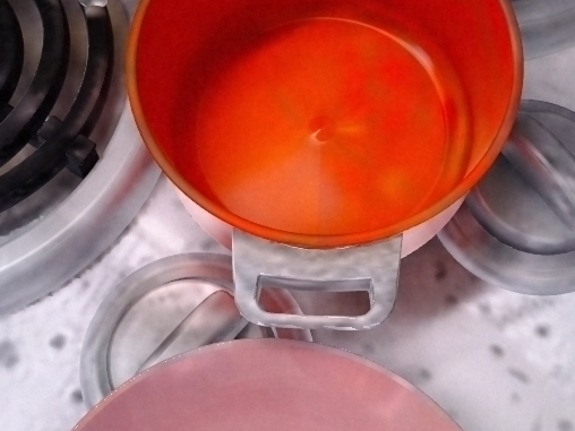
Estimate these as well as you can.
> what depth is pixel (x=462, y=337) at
~21.1 cm
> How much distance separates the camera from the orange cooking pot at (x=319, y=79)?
~22.9 cm
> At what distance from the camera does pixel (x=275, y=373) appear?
~18.1 cm
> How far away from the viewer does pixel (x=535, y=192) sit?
~21.4 cm
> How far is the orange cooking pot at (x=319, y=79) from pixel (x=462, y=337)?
~7.5 cm
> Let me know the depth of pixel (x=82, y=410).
~20.2 cm
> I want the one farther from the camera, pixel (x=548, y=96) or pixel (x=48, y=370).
pixel (x=548, y=96)
